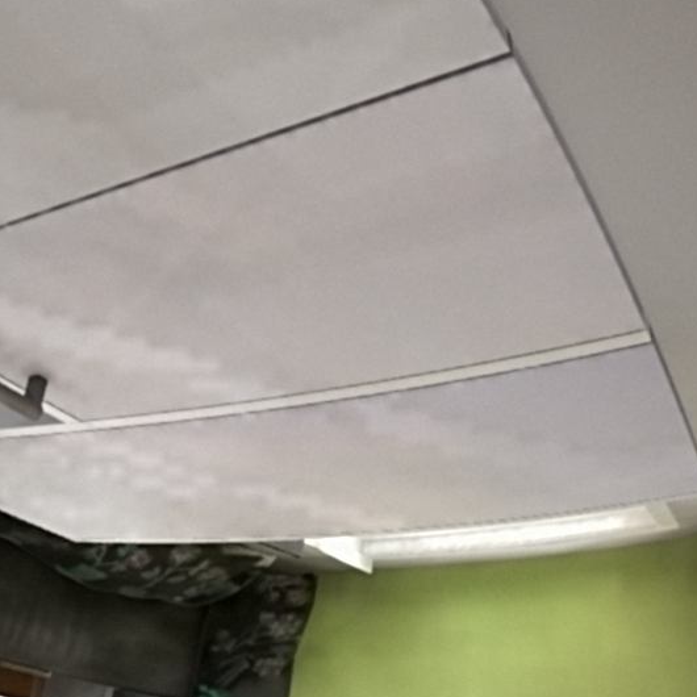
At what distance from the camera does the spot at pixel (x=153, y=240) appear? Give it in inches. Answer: 18.9 in.
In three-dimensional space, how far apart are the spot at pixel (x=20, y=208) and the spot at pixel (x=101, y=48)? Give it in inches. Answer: 5.9 in.
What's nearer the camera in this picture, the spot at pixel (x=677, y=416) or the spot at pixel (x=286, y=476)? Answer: The spot at pixel (x=677, y=416).
